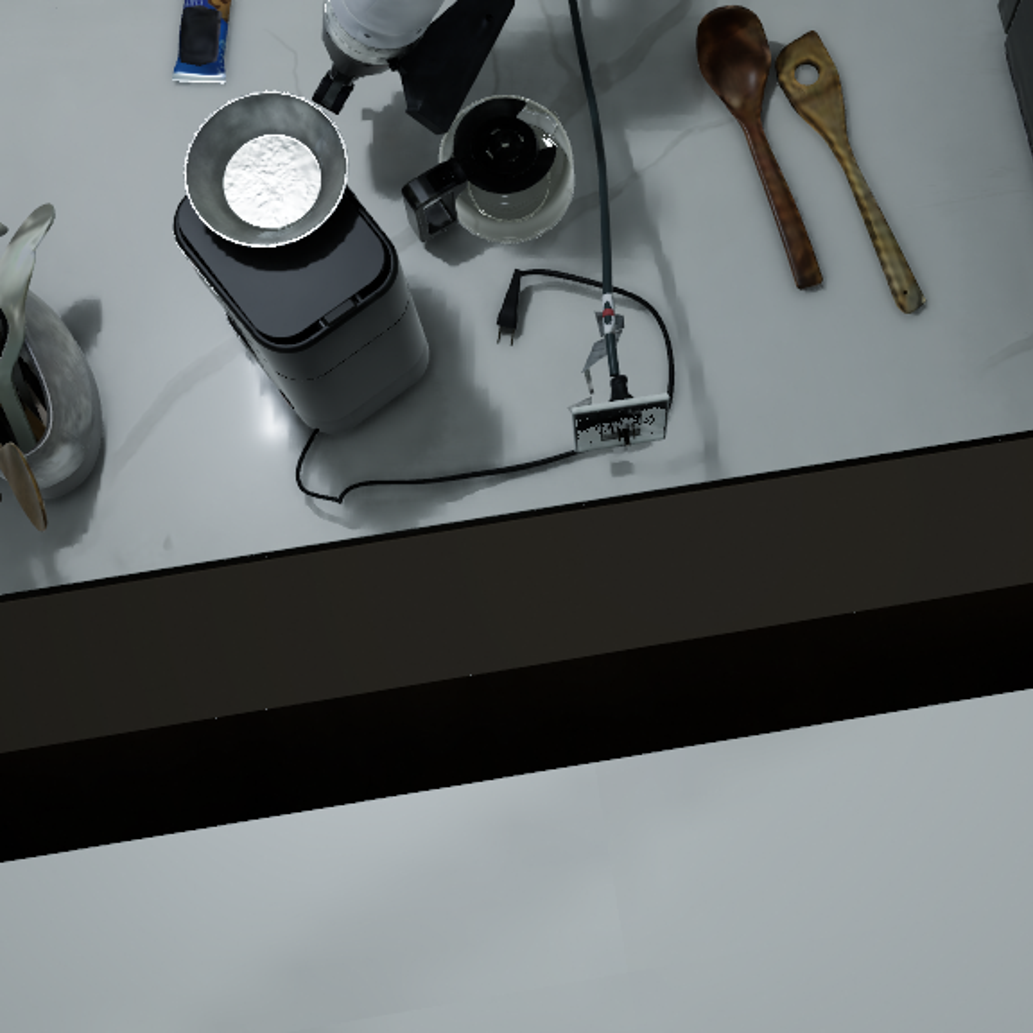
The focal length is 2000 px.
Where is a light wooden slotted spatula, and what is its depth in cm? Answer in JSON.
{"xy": [802, 51], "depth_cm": 197.2}
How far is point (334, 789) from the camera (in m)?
2.71
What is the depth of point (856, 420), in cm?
189.5
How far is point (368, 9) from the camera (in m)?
1.58
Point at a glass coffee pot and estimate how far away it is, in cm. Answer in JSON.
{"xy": [486, 147], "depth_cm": 184.4}
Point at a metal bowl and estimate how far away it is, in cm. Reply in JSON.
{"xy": [289, 173], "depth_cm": 166.2}
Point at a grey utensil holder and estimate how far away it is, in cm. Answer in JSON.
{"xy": [72, 373], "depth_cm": 181.0}
